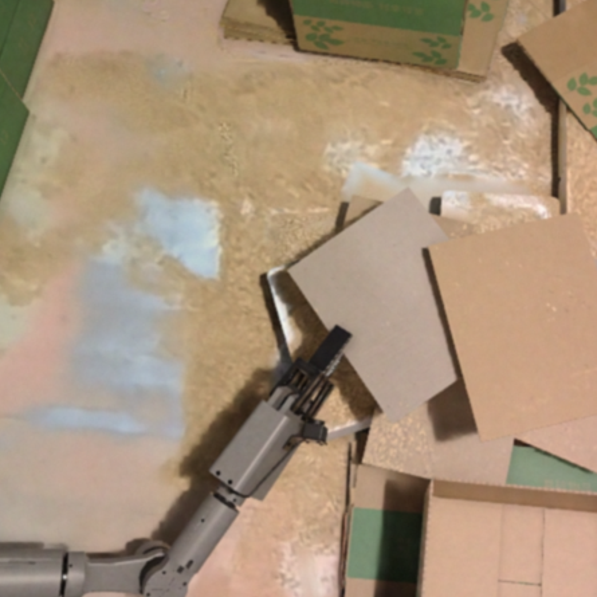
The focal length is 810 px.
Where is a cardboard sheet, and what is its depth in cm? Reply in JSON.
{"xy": [345, 273], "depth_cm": 96.6}
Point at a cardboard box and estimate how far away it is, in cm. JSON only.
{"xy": [424, 14], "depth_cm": 114.2}
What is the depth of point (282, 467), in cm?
93.3
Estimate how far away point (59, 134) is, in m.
1.25
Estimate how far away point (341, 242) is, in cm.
98.0
